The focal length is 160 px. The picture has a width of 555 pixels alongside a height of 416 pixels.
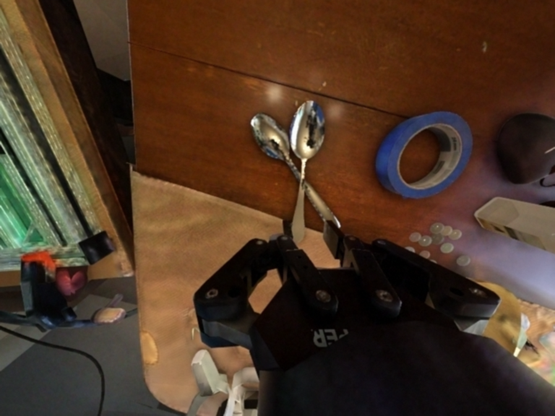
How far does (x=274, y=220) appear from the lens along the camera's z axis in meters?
0.260

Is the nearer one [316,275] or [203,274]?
[316,275]

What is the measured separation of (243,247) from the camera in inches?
4.26

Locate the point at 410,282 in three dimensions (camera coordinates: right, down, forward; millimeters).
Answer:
(82, 46, 101)

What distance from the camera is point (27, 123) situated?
18.9cm

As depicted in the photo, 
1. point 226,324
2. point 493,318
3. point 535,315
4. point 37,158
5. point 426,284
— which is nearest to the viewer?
point 226,324

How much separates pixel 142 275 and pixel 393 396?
37.7 centimetres

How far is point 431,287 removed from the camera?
84mm

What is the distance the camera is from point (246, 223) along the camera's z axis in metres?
0.262

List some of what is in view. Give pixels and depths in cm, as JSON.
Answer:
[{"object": "spice jar", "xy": [498, 214], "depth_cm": 24.1}, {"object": "silver spoon", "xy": [279, 146], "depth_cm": 21.3}, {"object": "black computer mouse", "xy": [529, 146], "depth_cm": 21.1}, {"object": "blue masking tape", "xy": [454, 129], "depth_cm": 20.1}]

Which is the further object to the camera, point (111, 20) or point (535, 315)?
point (111, 20)

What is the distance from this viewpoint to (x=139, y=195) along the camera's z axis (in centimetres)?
24.2

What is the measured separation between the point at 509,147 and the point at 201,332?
1.324 ft

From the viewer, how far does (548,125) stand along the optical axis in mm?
203

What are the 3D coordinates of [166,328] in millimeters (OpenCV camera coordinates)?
(-226, 247, 334)

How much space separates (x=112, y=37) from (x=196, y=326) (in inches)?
51.27

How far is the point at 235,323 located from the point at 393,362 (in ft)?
0.190

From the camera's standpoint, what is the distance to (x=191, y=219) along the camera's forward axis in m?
0.257
